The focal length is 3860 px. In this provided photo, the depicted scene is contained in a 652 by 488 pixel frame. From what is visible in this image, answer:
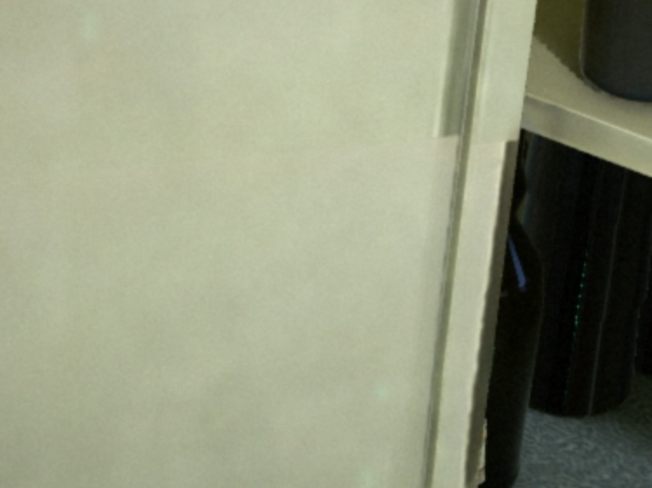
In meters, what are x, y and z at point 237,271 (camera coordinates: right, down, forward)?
(-0.043, 0.013, 1.867)

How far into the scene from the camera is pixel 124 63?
1763 mm

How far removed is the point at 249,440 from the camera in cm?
193.0

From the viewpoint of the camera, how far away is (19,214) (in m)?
1.78

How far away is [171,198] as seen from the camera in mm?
1820

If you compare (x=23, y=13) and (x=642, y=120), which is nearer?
(x=23, y=13)

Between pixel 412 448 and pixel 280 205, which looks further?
pixel 412 448

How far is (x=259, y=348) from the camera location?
6.237 ft

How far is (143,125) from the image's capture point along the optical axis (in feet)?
5.87

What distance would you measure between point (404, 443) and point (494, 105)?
0.665ft

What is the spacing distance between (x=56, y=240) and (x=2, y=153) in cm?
6.2

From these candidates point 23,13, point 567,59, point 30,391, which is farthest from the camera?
point 567,59

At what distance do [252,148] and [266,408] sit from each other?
6.23 inches

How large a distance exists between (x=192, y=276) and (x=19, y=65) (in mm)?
171

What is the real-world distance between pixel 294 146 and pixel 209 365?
0.12 metres

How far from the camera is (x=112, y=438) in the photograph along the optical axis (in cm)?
187.9

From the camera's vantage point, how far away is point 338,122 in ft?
6.08

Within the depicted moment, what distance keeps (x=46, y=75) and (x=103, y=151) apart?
0.06 m

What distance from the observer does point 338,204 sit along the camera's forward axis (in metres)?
1.88

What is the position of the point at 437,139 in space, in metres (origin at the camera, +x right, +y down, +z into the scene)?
(0.055, -0.051, 1.893)

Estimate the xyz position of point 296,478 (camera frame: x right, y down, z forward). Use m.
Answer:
(-0.015, 0.119, 1.961)

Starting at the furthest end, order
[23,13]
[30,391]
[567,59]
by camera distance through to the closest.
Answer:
[567,59] > [30,391] > [23,13]

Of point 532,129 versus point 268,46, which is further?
point 532,129
